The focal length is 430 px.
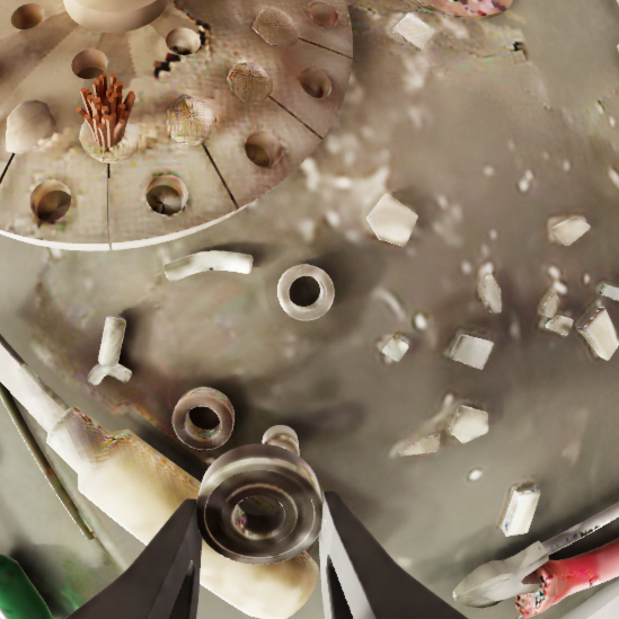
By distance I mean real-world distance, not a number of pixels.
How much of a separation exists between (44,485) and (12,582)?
51 millimetres

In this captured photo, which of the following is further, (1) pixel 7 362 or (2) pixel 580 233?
(2) pixel 580 233

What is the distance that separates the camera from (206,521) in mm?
91

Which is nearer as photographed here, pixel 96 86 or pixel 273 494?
pixel 96 86

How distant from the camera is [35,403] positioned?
111 millimetres

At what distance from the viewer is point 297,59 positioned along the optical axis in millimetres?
101

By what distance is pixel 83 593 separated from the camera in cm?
14.2

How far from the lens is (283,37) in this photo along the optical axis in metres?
0.10

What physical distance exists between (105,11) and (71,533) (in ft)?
0.58

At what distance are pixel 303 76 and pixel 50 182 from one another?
7.2cm

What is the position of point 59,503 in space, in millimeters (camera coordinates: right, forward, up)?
(-95, 135, -77)

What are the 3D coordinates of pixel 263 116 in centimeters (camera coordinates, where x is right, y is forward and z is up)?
(-1.0, 9.7, 4.7)

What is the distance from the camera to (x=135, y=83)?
0.08 meters

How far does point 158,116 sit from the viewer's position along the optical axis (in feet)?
0.28

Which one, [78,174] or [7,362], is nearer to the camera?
[78,174]

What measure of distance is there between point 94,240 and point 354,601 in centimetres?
8.5

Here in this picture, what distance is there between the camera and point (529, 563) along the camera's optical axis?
0.465 feet
